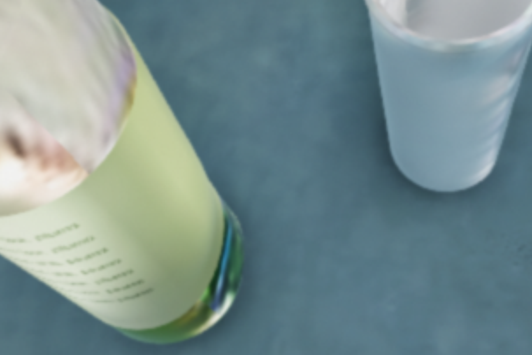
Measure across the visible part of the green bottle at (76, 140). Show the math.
Actual size ≈ 5.9 cm
Edges: (2, 254), (136, 49)
Size in pixels = √((136 − 2)² + (254 − 49)²) = 245 px
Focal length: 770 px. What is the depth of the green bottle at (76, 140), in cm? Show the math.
Distance = focal length × actual size ÷ size in pixels = 770 × 5.9 ÷ 245 = 18.5 cm
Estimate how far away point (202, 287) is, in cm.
26.3
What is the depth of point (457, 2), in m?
0.28
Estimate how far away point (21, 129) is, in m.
0.15
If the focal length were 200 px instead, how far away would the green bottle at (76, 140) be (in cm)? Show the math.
Distance = focal length × actual size ÷ size in pixels = 200 × 5.9 ÷ 245 = 4.8 cm
